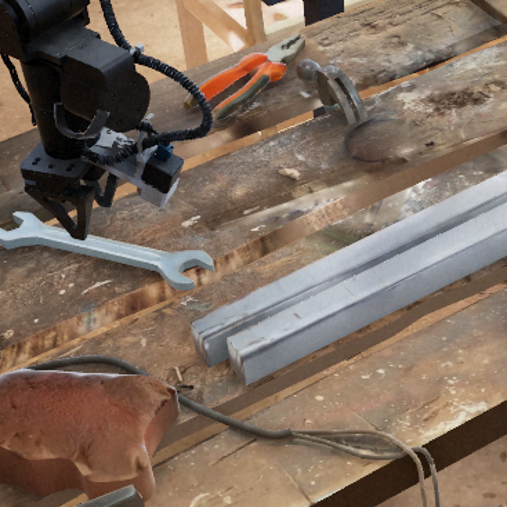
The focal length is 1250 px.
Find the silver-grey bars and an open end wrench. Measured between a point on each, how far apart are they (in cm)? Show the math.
Silver-grey bars: pixel (452, 250), depth ≈ 120.6 cm
Open end wrench: pixel (127, 252), depth ≈ 128.7 cm
Gap across the image ≈ 32.5 cm
Depth gap = 128.7 − 120.6 = 8.1 cm
Total distance = √(gap across the image² + depth gap²) = √(32.5² + 8.1²) = 33.5 cm
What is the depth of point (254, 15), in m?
2.400
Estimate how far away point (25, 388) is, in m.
1.079
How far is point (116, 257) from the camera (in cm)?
128.7
